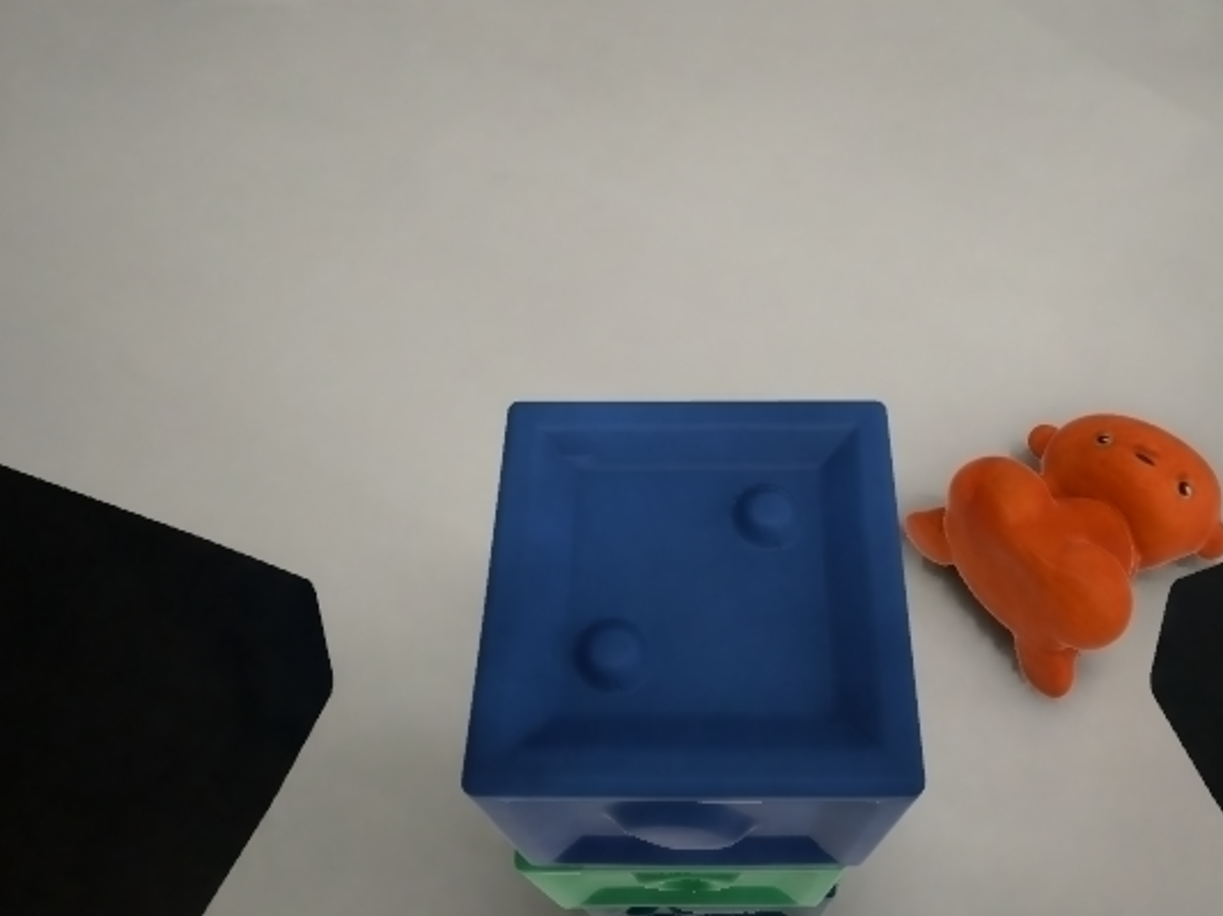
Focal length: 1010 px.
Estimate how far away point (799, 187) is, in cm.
38.4
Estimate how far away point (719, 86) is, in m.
0.41
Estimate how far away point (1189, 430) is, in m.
0.33
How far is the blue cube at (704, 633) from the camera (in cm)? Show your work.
Physical size ≈ 5.3 cm
Endpoints: (480, 633), (910, 633)
Size in pixels = 910 - 480 = 430 px
Distance from the camera = focal length * physical size / size in pixels = 1010 * 5.3 / 430 = 12.4 cm
